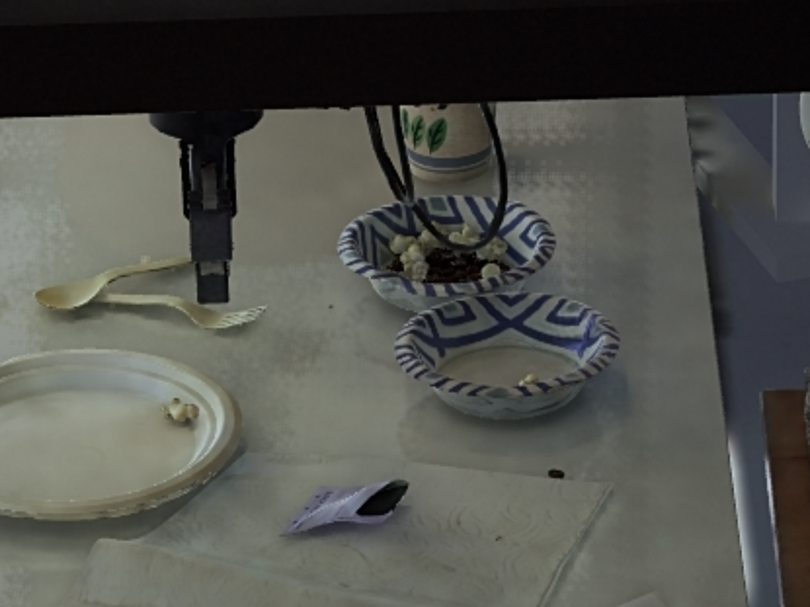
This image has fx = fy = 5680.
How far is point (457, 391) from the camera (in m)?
3.747
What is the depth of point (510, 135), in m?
4.153
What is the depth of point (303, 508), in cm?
367.1
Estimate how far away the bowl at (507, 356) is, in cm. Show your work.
Actual size: about 14.5 cm
Edges: (396, 356), (614, 356)
Apparent size = 614 - 396 = 218 px
Distance from the camera = focal length * actual size / apparent size = 5680 * 14.5 / 218 = 377.8 cm
